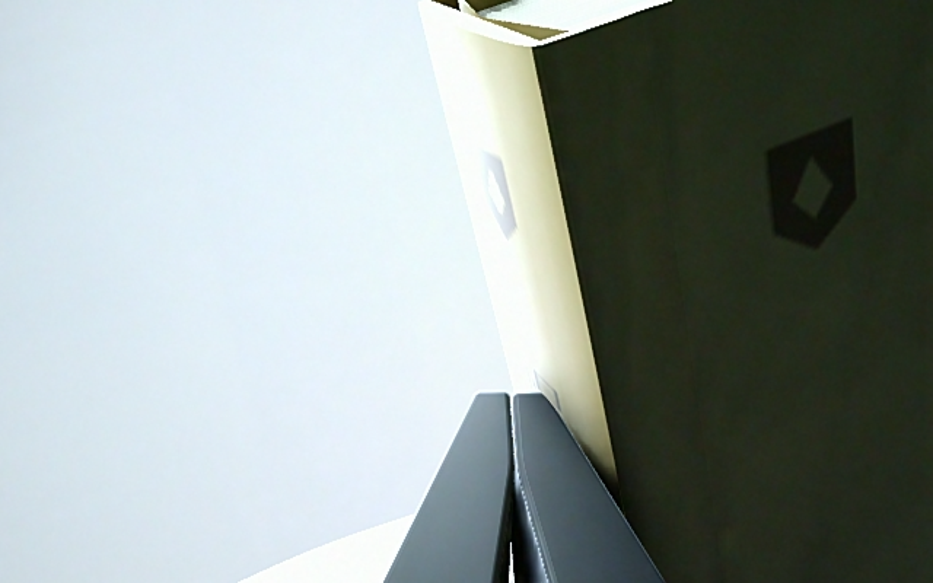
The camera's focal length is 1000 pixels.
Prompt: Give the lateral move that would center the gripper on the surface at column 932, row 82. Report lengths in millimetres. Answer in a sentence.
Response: The left-right offset of the surface at column 932, row 82 with respect to the end effector is 42mm right.

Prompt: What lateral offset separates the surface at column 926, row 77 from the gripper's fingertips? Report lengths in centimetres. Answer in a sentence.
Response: Compared with the fingertips, the surface at column 926, row 77 sits off to the side by 4.1cm right.

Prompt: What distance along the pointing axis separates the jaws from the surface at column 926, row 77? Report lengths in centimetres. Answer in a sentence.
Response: Projected onto the approach axis, the distance from the fingertips to the surface at column 926, row 77 comes to 0.6cm.

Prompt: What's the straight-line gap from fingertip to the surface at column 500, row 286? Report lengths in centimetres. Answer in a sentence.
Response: Distance from the claw tips to the surface at column 500, row 286 is estimated at 1.7cm.

